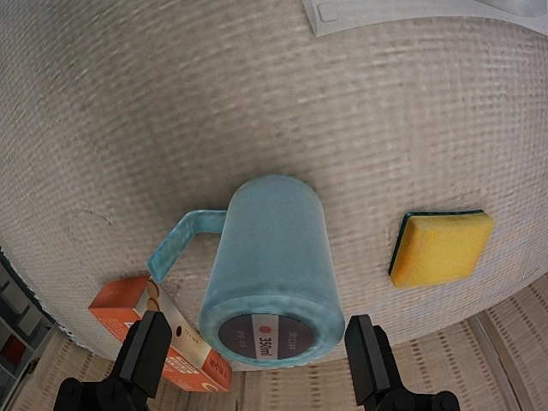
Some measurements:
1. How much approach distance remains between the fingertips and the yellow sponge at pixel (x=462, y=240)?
65 millimetres.
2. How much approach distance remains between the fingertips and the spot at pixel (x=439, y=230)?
69 millimetres.
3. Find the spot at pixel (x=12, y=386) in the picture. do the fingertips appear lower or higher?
Higher.
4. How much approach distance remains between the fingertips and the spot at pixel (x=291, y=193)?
70 millimetres.
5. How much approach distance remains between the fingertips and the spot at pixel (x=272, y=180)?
86 millimetres.
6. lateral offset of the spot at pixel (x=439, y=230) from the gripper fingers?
143 millimetres to the right.
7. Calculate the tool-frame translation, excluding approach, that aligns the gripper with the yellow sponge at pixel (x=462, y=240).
173 millimetres to the right, 10 millimetres down.
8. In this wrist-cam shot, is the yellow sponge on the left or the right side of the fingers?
Right.
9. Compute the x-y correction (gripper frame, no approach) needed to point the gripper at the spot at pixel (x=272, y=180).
8 millimetres to the right, 32 millimetres up.
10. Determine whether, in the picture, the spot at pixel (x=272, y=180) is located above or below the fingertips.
Above.
